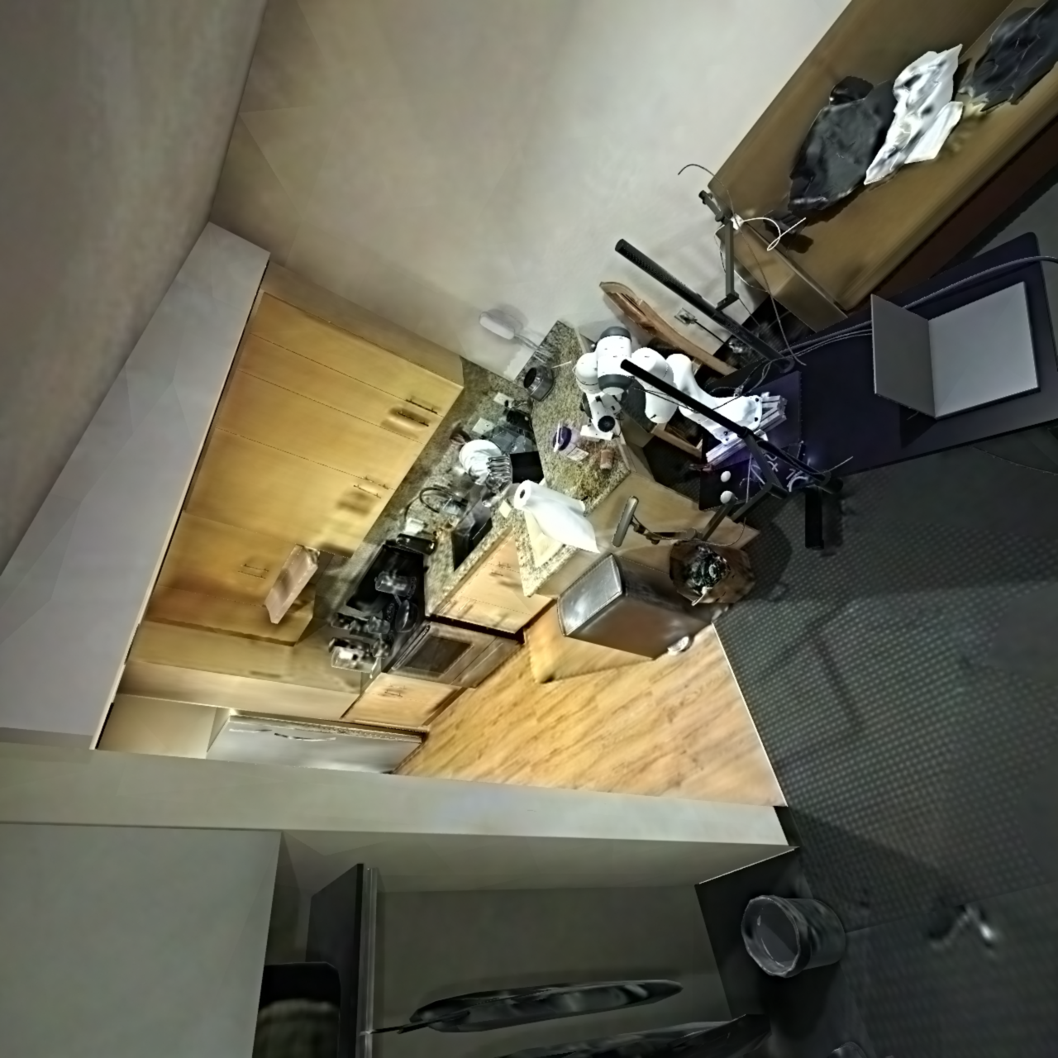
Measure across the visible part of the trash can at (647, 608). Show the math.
Real size ≈ 77.9 cm
Edges: (566, 589), (709, 624)
Apparent size = √((709 - 566)² + (624 - 589)²) = 147 px
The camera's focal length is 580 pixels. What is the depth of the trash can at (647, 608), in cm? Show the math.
Distance from the camera = focal length · real size / apparent size = 580 · 77.9 / 147 = 307.4 cm
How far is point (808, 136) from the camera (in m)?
2.505
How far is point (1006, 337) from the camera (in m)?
1.584
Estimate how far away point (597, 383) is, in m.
1.964
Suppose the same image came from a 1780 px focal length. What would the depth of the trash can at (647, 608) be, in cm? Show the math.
Distance from the camera = focal length · real size / apparent size = 1780 · 77.9 / 147 = 943.3 cm
